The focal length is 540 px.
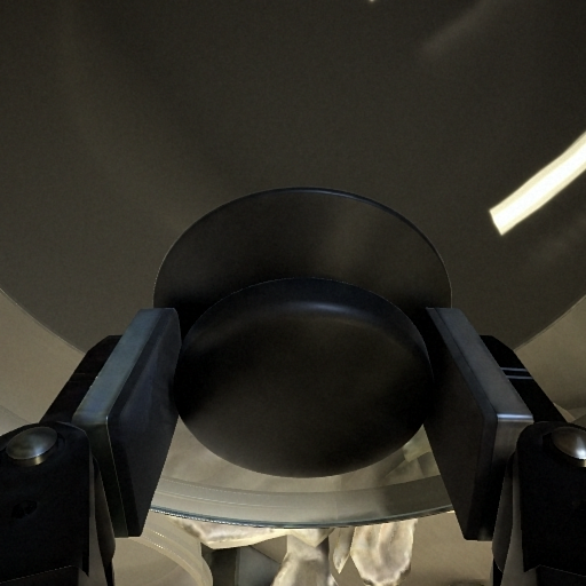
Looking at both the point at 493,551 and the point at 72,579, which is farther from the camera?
the point at 493,551

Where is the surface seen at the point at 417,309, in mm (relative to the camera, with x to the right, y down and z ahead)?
(23, 3, 101)

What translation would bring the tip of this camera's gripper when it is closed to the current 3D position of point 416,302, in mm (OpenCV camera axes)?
(22, -9, -10)

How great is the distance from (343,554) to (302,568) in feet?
0.14

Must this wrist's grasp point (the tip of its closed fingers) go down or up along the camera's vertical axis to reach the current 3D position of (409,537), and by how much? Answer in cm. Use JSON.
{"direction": "down", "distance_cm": 15.8}

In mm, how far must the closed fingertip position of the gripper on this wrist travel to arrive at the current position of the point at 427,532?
494

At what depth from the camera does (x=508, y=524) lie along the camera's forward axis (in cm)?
6.5

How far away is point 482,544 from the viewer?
544 millimetres

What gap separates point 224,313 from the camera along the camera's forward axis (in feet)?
0.27

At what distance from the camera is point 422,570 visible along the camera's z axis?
580mm

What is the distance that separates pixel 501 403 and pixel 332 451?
3.1cm

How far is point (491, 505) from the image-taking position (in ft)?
0.24

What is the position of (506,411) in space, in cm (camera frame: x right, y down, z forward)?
(2.8, 1.6, 7.0)

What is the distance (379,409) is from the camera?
0.09 m

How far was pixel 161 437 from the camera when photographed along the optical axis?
0.09 m

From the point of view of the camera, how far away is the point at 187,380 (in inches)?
3.43

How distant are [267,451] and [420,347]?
32 millimetres

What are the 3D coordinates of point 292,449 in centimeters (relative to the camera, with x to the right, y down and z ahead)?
(0.0, 2.6, 9.0)

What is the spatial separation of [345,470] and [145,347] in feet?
0.14

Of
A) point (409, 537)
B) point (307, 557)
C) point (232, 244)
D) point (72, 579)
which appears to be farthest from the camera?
point (307, 557)

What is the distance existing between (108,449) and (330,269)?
0.04 m

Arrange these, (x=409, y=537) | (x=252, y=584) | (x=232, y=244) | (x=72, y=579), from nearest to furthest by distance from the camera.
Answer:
(x=72, y=579)
(x=232, y=244)
(x=409, y=537)
(x=252, y=584)

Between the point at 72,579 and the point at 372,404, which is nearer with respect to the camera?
the point at 72,579

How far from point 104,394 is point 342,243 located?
4.5cm

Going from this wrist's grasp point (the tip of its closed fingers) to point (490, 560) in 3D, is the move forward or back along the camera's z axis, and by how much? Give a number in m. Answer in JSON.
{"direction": "forward", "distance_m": 0.455}

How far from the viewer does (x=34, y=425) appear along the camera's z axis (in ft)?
0.22

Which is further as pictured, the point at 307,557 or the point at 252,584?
the point at 252,584
